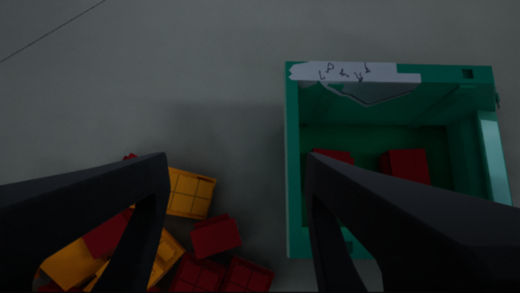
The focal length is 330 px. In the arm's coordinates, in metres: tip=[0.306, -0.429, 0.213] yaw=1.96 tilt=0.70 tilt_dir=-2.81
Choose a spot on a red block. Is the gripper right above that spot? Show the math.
Red block: pixel (227, 232)
Going straight down, the gripper lands at: (240, 203)
Error right in the picture ≈ -0.008 m
Error up in the picture ≈ -0.022 m
Picture right, in the arm's axes = (cos(yaw), sin(yaw)) = (cos(1.96), sin(1.96)) = (-0.379, 0.925)
Picture up, in the arm's axes = (-sin(yaw), cos(yaw)) = (-0.925, -0.379)
Move = error right × picture right + error up × picture up = -0.008 × (-0.379, 0.925) + (-0.022) × (-0.925, -0.379) = (0.023, 0.001) m
New position = tip + move = (0.306, -0.429) + (0.023, 0.001) = (0.329, -0.428) m
Length of the move = √(0.023² + 0.001²) = 0.023 m
Lined up (within 0.02 m)? 0.023 ≥ 0.02, so no
